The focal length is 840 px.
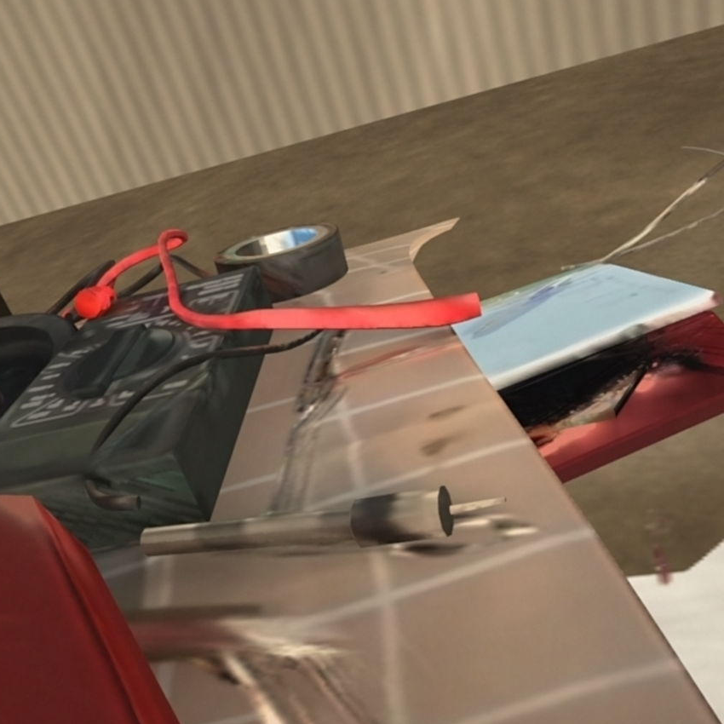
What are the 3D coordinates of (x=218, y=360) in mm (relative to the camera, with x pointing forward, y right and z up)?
(252, -43, 0)

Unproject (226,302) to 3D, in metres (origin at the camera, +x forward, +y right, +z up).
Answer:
(0.289, -0.046, 0.020)

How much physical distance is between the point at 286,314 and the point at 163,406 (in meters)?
0.051

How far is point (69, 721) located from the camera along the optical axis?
108 mm

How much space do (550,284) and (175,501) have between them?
0.645m

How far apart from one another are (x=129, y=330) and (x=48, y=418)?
47mm

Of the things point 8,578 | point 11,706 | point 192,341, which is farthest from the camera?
point 192,341

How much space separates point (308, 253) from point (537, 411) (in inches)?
12.86

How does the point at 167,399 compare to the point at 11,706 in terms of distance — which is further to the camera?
the point at 167,399

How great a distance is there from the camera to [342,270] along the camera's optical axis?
37.2cm

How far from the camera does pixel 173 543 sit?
0.206 meters

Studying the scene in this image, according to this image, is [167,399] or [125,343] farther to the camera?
[125,343]

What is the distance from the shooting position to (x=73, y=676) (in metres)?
0.116

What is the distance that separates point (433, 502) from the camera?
180 millimetres

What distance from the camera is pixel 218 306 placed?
0.288 metres

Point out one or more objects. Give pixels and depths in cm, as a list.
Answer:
- slim grey rod (359, 520): 18.6 cm

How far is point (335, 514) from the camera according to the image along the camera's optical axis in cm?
19.2

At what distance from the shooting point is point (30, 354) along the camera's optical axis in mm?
357
